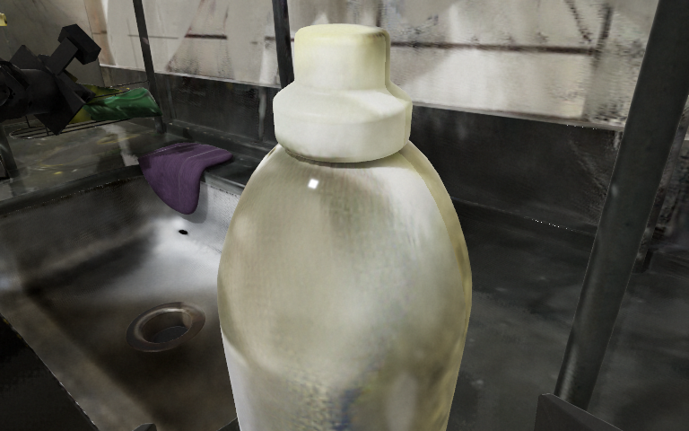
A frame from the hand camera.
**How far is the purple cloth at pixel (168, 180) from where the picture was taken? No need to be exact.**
28 inches.

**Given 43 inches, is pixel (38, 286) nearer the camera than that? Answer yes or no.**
Yes.

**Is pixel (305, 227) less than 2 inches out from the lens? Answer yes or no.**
No.

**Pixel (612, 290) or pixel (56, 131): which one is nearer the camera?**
Pixel (612, 290).

